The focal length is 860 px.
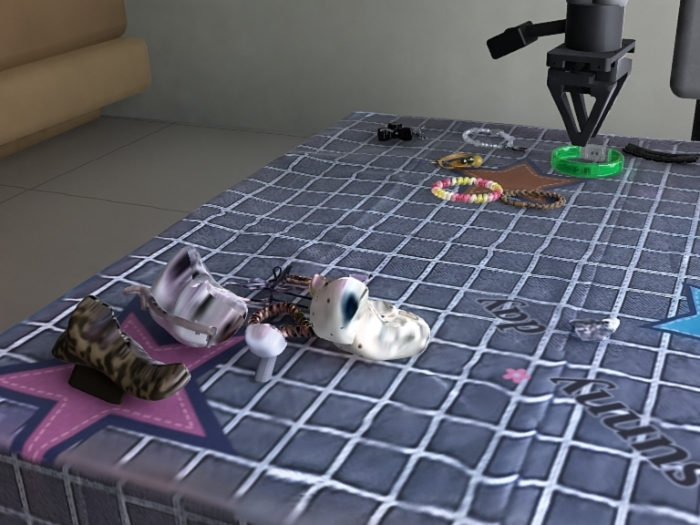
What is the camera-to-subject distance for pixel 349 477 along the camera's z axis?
1.613 ft

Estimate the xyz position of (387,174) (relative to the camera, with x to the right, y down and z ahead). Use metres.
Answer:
(0.042, -0.098, 0.956)

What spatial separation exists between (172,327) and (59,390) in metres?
0.086

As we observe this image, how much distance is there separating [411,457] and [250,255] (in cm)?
32.6

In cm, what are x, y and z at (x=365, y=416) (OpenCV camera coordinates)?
(1.0, 9.8, 54.2)

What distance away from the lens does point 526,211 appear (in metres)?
0.852

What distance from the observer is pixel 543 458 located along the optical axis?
49.9 centimetres

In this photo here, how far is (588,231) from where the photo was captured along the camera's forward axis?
80.1 centimetres

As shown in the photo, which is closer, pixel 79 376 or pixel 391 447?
pixel 391 447

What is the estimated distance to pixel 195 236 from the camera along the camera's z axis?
818mm

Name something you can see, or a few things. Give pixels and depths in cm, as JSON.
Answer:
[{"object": "leopard print accessory", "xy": [108, 373], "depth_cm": 55.6}, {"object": "cream speckled accessory", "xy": [395, 332], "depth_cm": 59.3}, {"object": "green plastic bangle", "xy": [616, 166], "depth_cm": 93.4}, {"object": "braided hair tie", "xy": [535, 192], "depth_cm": 88.6}]

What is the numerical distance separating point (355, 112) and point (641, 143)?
0.389m

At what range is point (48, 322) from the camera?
2.196ft

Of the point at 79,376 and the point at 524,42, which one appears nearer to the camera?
the point at 79,376

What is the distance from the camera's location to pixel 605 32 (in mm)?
851

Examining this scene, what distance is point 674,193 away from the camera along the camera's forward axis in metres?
0.888

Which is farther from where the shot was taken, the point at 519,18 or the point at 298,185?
the point at 519,18

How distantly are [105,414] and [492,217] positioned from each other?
436 millimetres
